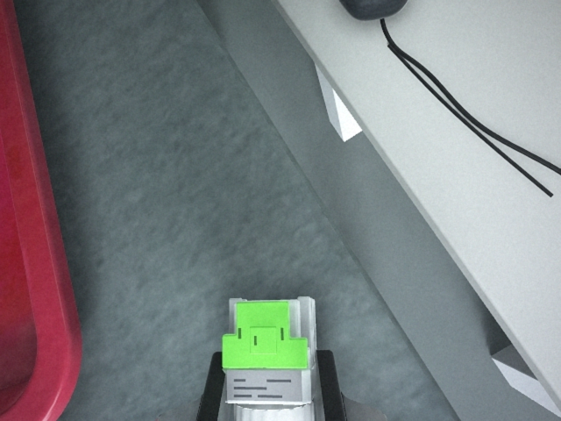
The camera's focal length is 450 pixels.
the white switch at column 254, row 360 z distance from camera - 15 cm
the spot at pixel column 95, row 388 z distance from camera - 20 cm
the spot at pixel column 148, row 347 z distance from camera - 20 cm
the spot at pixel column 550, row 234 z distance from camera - 29 cm
